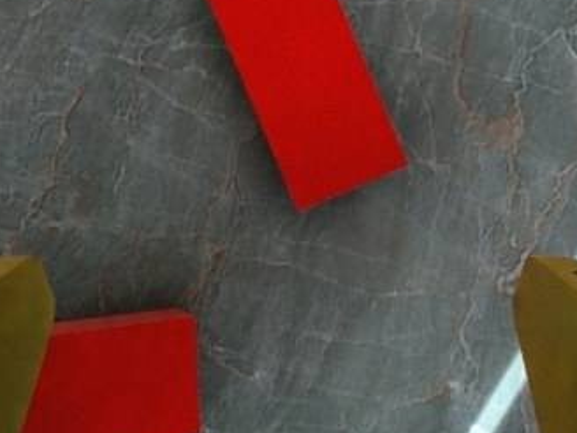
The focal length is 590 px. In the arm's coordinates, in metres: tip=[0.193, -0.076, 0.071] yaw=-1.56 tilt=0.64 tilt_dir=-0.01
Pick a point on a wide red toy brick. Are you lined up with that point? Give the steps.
Wide red toy brick: pixel (301, 11)
Going straight down, the gripper lands at: (290, 237)
Gap right in the picture ≈ 0.004 m
Gap up in the picture ≈ 0.060 m
Picture right, in the arm's axes = (cos(yaw), sin(yaw)) = (cos(-1.56), sin(-1.56)) = (0.011, -1.000)
Picture up, in the arm's axes = (-sin(yaw), cos(yaw)) = (1.000, 0.011)
Move = gap right × picture right + gap up × picture up = 0.004 × (0.011, -1.000) + 0.060 × (1.000, 0.011) = (0.060, -0.003) m
Target = tip + move = (0.193, -0.076) + (0.060, -0.003) = (0.253, -0.079) m
Distance to move = √(0.060² + (-0.003)²) = 0.060 m
Lined up (within 0.02 m)? 0.060 ≥ 0.02, so no
